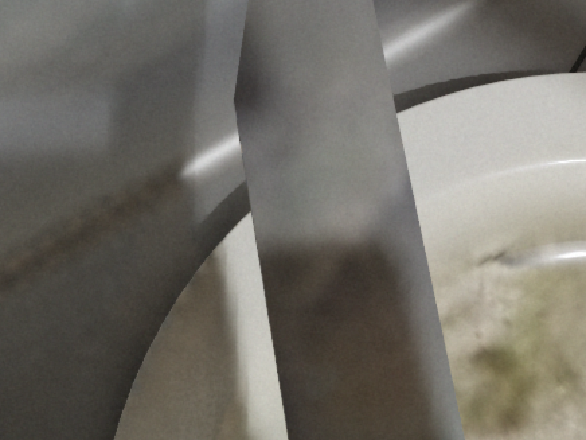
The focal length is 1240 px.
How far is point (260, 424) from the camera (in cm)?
32.7
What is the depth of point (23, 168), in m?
0.33
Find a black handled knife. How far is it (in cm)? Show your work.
Location: (321, 222)
Edges: (262, 281), (424, 247)
Apparent span = √((424 - 262)² + (281 - 247)²) = 166 px
Real span ≈ 2.3 cm
Depth = focal length · real span / apparent span = 1240 · 2.3 / 166 = 17.2 cm
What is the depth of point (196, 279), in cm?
33.2
